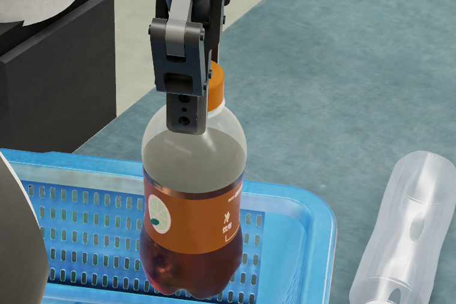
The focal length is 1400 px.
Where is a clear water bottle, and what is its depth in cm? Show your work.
Location: (399, 237)
Edge pixels: (373, 228), (440, 250)
Size in pixels = sqrt((440 - 373)**2 + (250 - 228)**2) = 71 px
Physical size ~ 5.0 cm
Distance from the camera = focal length * physical size / size in pixels = 1400 * 5.0 / 71 = 98.6 cm
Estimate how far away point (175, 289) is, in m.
0.850
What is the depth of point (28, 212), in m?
0.399
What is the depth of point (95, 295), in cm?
98.0
